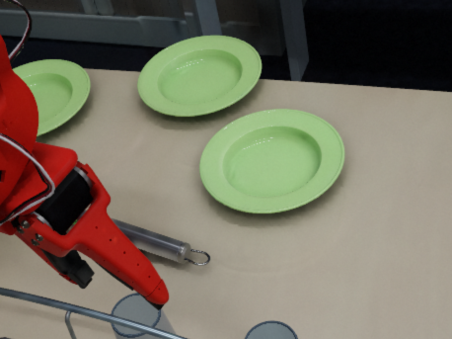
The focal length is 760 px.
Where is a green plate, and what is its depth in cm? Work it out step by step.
Location: (192, 83)
Endpoints: (138, 91), (261, 60)
Size in the image = sqrt((261 - 138)**2 + (91 - 60)**2) = 127 px
Real size ~ 12.7 cm
Depth = focal length * real size / size in the image = 760 * 12.7 / 127 = 76.0 cm
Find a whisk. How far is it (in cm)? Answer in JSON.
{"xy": [139, 240], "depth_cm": 62.3}
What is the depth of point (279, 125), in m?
0.687
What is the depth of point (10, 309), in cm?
62.4
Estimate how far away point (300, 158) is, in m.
0.670
